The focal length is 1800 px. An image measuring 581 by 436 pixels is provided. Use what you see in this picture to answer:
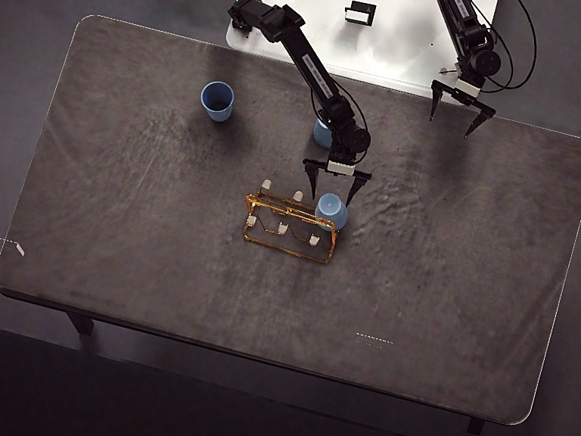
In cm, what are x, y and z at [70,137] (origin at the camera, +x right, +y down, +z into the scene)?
(-57.3, -21.0, 470.0)

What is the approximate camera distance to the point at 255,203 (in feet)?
15.180

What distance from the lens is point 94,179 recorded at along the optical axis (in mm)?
4664

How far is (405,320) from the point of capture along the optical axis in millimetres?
4534

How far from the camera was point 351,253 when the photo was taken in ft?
15.055

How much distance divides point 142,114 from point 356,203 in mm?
609

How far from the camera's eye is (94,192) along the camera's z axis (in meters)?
4.654

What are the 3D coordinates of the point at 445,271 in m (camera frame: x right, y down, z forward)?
(0.394, 0.135, 4.568)

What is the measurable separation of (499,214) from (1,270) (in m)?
1.280

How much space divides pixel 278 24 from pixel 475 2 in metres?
0.657

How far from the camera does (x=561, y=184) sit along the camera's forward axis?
4626mm

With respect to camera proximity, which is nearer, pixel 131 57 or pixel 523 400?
pixel 523 400

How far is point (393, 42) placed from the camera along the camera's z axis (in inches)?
186.76

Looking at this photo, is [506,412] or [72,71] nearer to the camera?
[506,412]

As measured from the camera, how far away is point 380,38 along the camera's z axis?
4748mm

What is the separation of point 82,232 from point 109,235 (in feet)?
0.234
